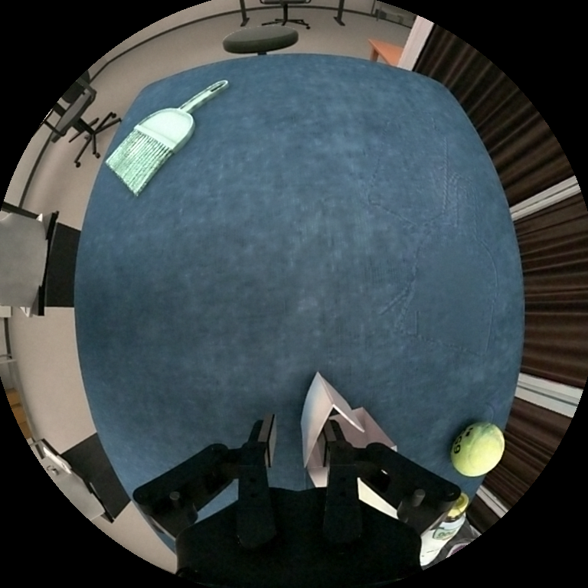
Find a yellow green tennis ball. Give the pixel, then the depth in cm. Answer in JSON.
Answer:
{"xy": [477, 444], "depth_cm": 11.4}

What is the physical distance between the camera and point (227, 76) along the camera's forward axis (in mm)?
181

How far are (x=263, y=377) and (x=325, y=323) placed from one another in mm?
67

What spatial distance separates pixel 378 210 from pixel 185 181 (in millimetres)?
187

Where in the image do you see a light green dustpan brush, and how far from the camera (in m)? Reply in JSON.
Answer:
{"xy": [174, 128], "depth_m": 0.169}

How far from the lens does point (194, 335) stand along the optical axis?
16.1 centimetres

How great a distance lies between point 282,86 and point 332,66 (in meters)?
0.109

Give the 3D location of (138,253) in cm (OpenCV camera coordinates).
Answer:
(-15.2, -3.9, 16.5)

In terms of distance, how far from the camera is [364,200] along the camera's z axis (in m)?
0.168

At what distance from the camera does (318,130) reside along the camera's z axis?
0.173 metres

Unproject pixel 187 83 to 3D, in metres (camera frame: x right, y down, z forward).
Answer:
(-0.171, -0.337, 0.181)

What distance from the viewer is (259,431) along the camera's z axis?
0.113 meters

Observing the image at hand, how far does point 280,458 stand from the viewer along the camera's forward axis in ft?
0.511

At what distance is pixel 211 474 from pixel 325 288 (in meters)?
0.151

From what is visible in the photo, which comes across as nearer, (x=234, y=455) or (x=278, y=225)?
(x=234, y=455)

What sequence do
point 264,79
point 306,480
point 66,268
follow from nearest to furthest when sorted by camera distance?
point 306,480 → point 264,79 → point 66,268

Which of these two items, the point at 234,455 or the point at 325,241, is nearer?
the point at 234,455

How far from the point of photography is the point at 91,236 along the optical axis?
16.6 centimetres

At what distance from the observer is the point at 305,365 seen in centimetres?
16.1
